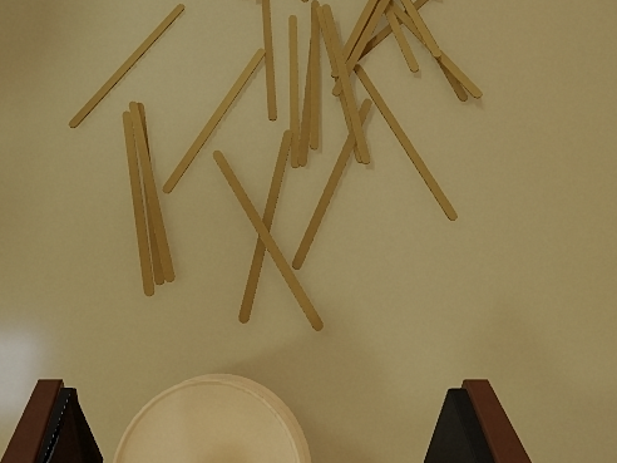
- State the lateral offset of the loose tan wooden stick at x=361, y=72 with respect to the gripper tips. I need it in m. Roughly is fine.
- I'd say 0.07 m right.
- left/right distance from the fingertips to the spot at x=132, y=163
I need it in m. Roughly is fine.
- It comes to 0.06 m left.
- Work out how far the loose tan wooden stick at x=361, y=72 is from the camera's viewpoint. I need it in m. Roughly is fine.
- About 0.32 m from the camera.
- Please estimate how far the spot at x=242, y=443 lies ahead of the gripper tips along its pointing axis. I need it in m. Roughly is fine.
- About 0.02 m.
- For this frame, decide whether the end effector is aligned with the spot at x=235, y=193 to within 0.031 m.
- no
